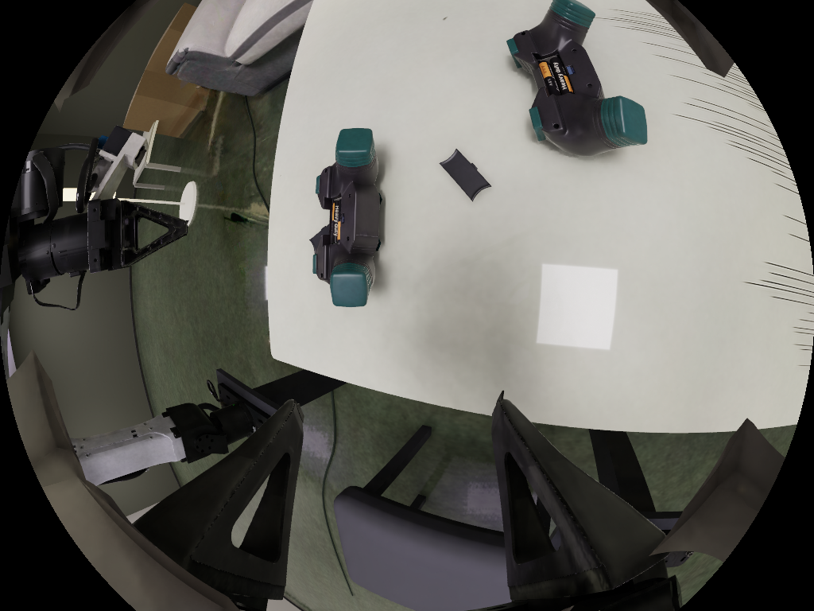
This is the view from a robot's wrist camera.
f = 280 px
(1) What is the depth gap between the gripper fingertips and the u-shaped gadget @ (358, 193), along the approach direction only in cm?
Solution: Roughly 18.9 cm ahead of the tips.
(2) Teleop here — fingers closer to the spot at (443, 74) or the dark grey battery cover @ (469, 172)?
Solution: closer: the dark grey battery cover @ (469, 172)
(3) The spot at (309, 115), relative to the gripper: left side or right side?
Solution: My answer: left.
(4) Is the u-shaped gadget @ (358, 193) located on the left relative to the gripper in this image? Write 1 for yes and 0 for no.
Solution: 1
